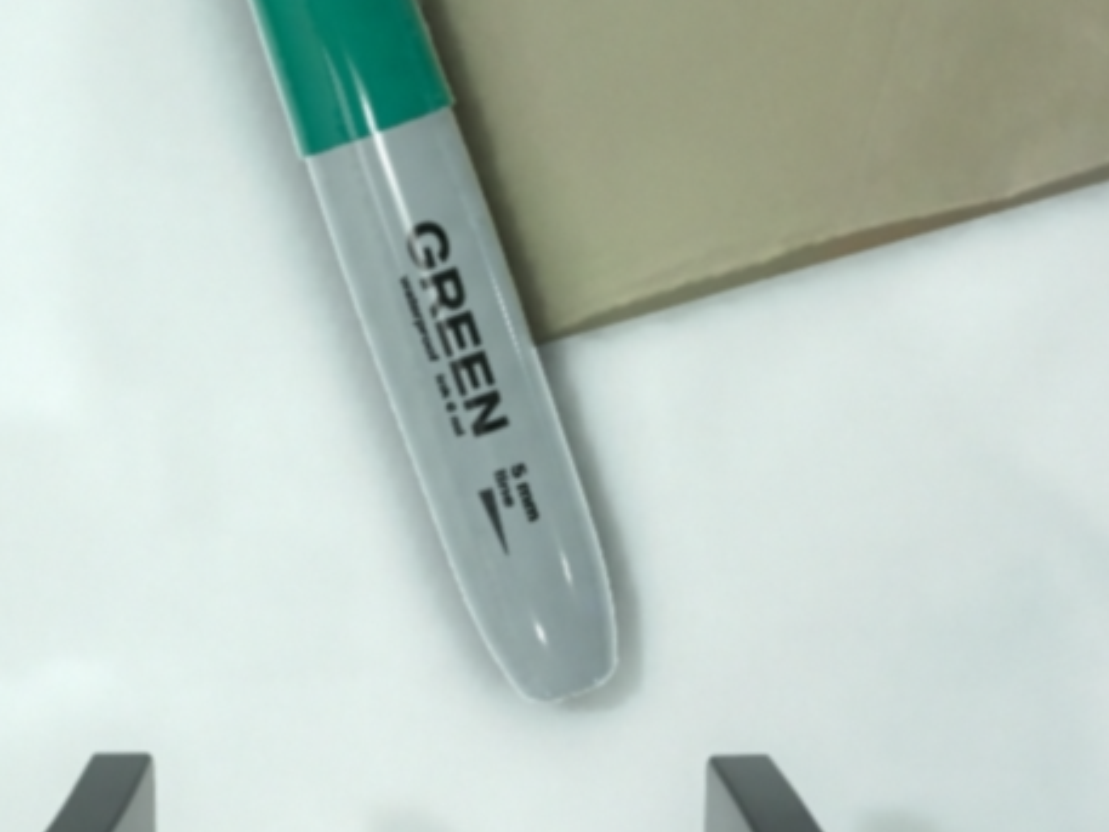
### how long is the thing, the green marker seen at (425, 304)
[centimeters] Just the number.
8.4

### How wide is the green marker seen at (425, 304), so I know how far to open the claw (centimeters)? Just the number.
2.1

